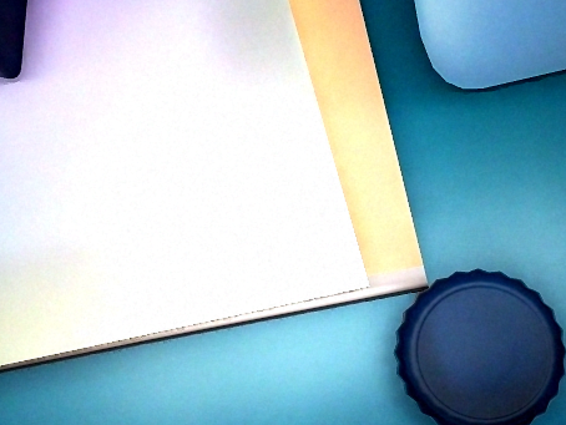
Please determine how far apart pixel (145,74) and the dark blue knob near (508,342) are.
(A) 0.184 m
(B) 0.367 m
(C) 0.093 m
C

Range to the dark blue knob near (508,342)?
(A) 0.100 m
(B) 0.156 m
B

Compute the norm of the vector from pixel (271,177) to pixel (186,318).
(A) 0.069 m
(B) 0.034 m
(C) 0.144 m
B

